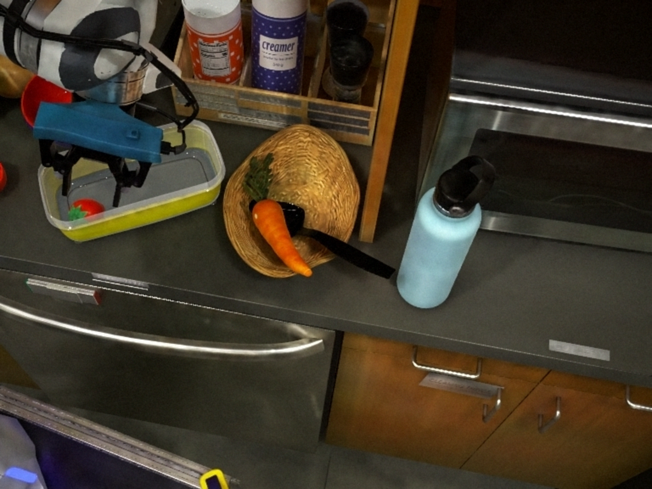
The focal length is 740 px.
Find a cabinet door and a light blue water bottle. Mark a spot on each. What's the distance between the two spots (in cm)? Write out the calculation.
Cabinet door: pixel (440, 407), depth ≈ 128.1 cm
Light blue water bottle: pixel (435, 243), depth ≈ 82.9 cm
Offset in the image plane ≈ 29.4 cm
Depth offset = 128.1 - 82.9 = 45.2 cm
Straight-line distance = sqrt(offset in the image plane^2 + depth offset^2) = sqrt(29.4^2 + 45.2^2) = 53.9 cm
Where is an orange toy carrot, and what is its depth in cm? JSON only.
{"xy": [273, 226], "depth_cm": 93.9}
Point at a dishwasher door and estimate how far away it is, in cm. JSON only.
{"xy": [238, 355], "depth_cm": 102.4}
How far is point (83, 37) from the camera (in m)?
0.678
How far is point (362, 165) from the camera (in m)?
1.088
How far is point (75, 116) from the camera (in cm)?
80.5
